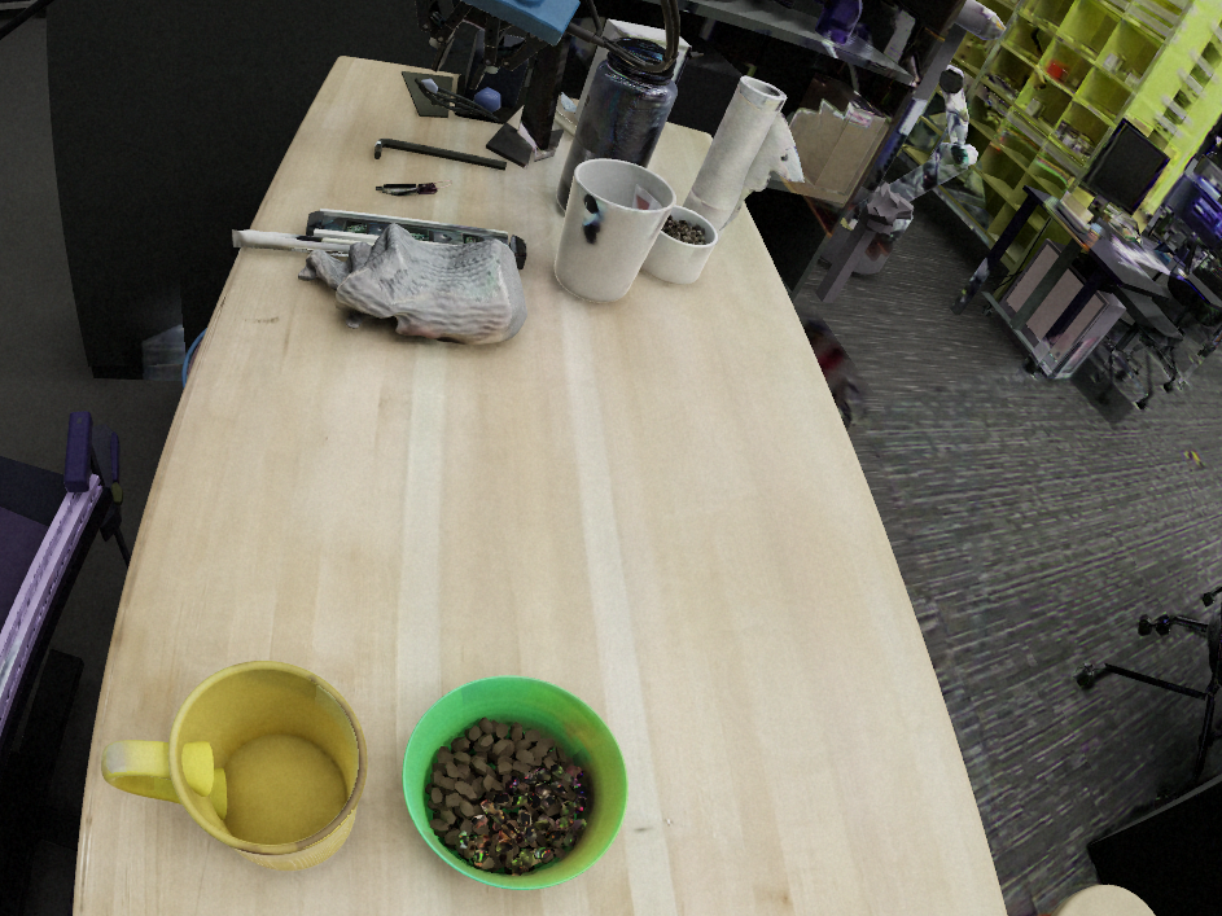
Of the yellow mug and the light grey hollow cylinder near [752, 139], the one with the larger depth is the light grey hollow cylinder.
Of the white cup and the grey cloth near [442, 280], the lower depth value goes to the grey cloth.
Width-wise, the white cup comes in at 89 millimetres.
